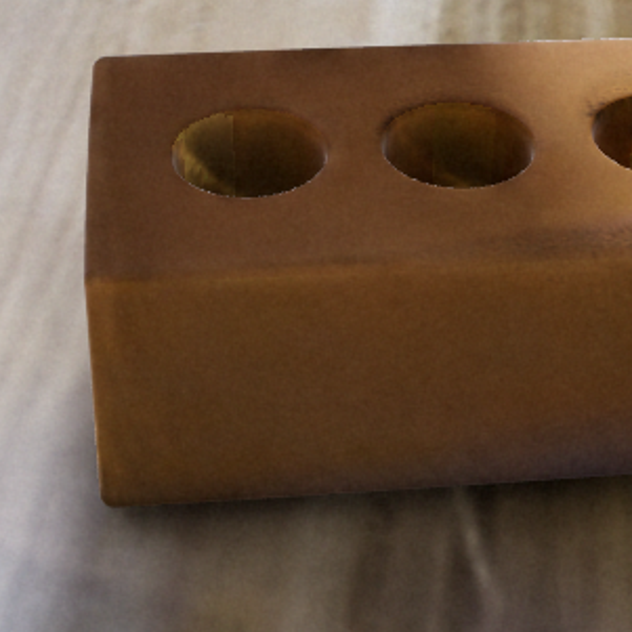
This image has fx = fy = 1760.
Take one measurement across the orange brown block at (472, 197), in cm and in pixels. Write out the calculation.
True size ≈ 6.4 cm
Opposite edges: (463, 44), (489, 482)
Apparent size = √((489 - 463)² + (482 - 44)²) = 439 px
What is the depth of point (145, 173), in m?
0.23
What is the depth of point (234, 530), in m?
0.23
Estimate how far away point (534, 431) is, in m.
0.23
